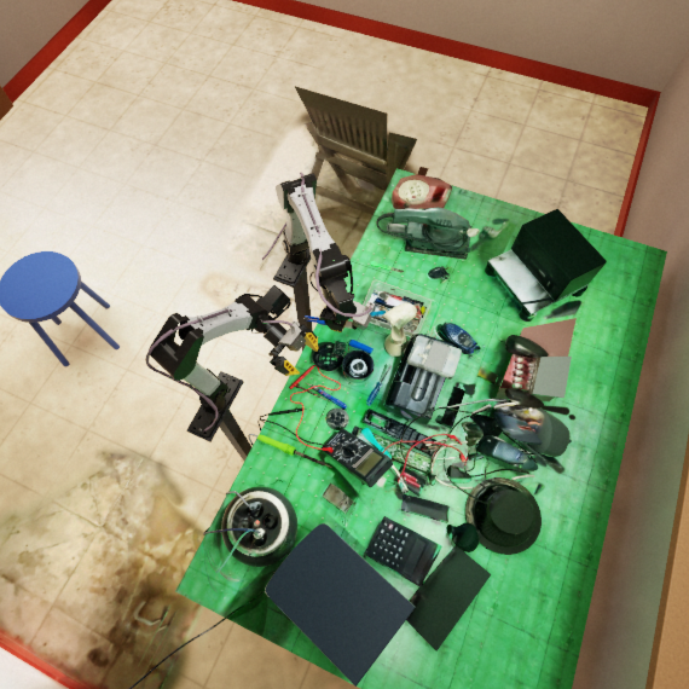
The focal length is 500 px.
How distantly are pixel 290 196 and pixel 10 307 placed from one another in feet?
4.843

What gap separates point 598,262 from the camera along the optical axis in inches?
61.32

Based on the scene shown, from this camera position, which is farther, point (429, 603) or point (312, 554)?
point (429, 603)

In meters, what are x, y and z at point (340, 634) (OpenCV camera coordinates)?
(-0.014, 0.612, 1.024)

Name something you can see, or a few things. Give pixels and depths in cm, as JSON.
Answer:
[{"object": "black calculator", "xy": [406, 543], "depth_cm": 131.2}, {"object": "black rectangular slab", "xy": [430, 611], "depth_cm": 124.4}, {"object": "drawer cabinet", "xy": [318, 590], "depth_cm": 106.0}, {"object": "grey box", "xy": [551, 369], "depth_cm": 133.5}]

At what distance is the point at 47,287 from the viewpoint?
206.8cm

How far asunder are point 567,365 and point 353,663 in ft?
2.911

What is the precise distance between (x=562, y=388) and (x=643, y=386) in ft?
1.841

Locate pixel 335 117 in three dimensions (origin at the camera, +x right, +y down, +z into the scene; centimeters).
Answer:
(-5.8, -107.8, 247.0)

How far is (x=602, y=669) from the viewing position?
1.237m

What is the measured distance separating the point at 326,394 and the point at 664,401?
3.243 feet

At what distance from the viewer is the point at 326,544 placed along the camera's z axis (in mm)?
1103

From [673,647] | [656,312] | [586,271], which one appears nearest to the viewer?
[673,647]

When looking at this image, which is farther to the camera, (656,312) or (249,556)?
(656,312)

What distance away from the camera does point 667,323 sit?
171.3 cm

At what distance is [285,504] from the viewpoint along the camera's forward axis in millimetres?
1326

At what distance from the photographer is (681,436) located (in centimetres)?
134.2

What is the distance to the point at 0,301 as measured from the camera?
2.033 meters
